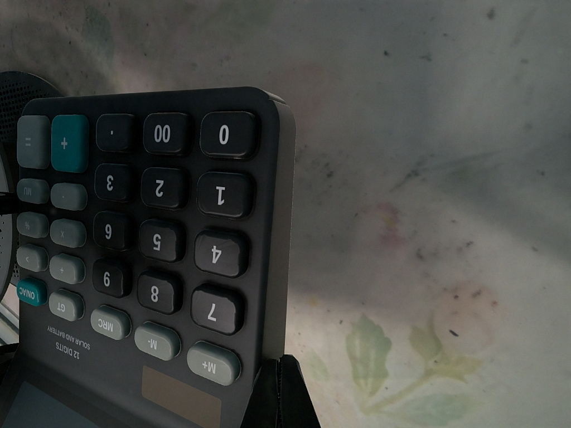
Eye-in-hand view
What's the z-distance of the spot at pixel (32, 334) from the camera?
5.3 in.
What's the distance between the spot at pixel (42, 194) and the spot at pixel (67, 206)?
0.7 in.
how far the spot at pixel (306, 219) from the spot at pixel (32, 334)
5.7 in.
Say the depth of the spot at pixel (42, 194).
4.8 in.
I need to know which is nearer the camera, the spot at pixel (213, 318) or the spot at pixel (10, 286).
The spot at pixel (213, 318).
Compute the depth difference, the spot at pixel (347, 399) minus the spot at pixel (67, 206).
3.7 in.
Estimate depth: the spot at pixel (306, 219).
7.9 in.
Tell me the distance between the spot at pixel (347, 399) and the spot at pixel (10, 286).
13.3 in.
